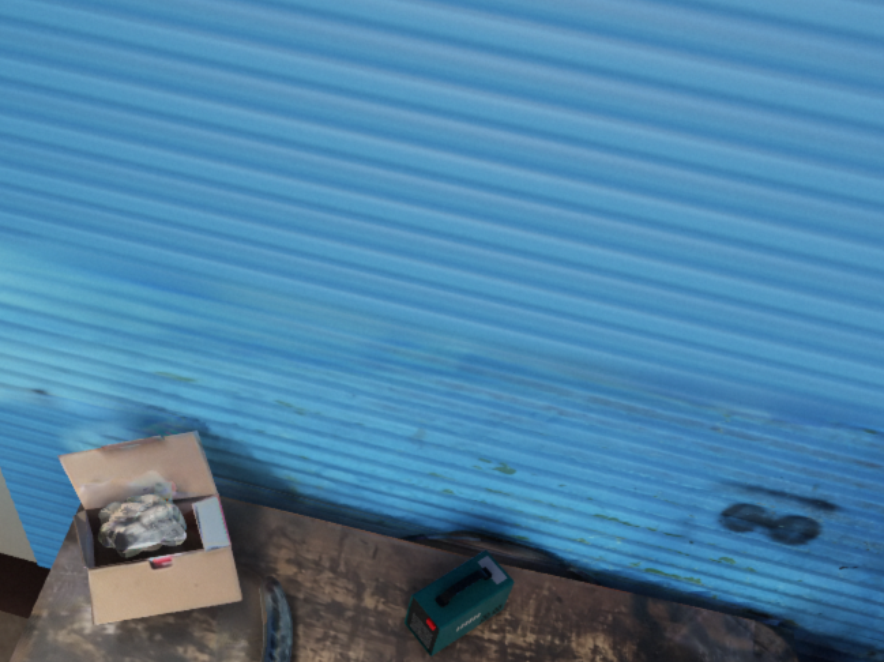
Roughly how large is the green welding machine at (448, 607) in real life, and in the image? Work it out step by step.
True span ≈ 26.7 cm
Endpoints: (411, 632), (505, 571)
Span in pixels = √((505 − 411)² + (632 − 571)²) = 112 px
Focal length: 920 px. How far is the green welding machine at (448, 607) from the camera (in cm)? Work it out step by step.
Depth = focal length × true span / span in pixels = 920 × 26.7 / 112 = 219.3 cm
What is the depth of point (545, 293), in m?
1.745
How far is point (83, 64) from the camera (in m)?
1.610
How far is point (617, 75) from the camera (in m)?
1.392
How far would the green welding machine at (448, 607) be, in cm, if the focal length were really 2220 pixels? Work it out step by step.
Depth = focal length × true span / span in pixels = 2220 × 26.7 / 112 = 529.2 cm
